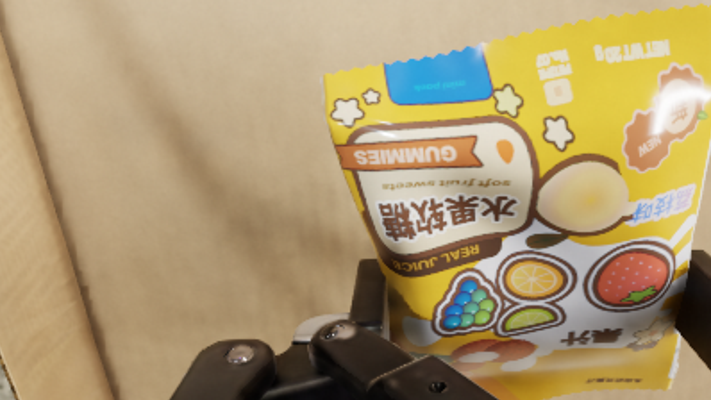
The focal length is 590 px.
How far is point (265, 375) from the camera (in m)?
0.103
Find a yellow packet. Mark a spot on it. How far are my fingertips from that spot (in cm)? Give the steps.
Where the fingertips would meet: pixel (523, 276), depth ≈ 16.9 cm
Yellow packet: pixel (465, 179), depth ≈ 12.5 cm
Ahead = object depth − fingertip depth = 12.5 − 16.9 = -4.4 cm
Right of the fingertips ≈ -2.0 cm
Down from the fingertips ≈ -2.7 cm
Straight-line distance = √(ahead² + right² + down²) = √((-4.4)² + (-2.0)² + (-2.7)²) = 5.5 cm
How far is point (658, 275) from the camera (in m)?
0.144
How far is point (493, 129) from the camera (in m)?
0.124
